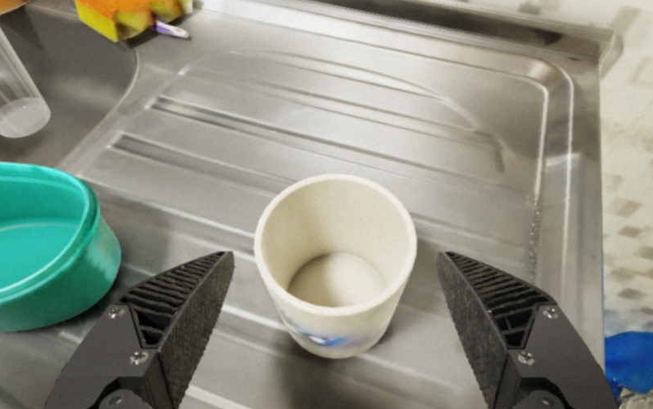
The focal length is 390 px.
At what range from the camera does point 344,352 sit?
22.2cm

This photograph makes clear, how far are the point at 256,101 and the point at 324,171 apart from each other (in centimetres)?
10.9

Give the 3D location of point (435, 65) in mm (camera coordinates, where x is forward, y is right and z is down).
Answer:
(398, 112, -141)

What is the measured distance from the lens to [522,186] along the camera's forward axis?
0.31 m

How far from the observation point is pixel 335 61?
1.331ft

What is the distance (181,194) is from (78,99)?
0.34m

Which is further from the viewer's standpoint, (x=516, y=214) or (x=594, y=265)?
(x=516, y=214)

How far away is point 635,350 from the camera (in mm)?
722

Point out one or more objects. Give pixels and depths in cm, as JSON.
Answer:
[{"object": "painted cup", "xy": [335, 254], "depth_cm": 27.0}, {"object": "teal plastic tub", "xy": [9, 267], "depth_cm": 27.7}]

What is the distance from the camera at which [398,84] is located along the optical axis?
0.38m

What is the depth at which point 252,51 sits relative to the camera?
1.380 ft

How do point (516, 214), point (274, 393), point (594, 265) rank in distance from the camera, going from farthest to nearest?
point (516, 214) → point (594, 265) → point (274, 393)

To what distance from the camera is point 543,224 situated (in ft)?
0.93

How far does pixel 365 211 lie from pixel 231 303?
0.11 m

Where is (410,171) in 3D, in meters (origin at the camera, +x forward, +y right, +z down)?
(0.320, 0.069, -0.027)

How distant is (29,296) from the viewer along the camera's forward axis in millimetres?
216

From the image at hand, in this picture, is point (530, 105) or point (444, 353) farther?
point (530, 105)

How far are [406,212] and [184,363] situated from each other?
11.7cm
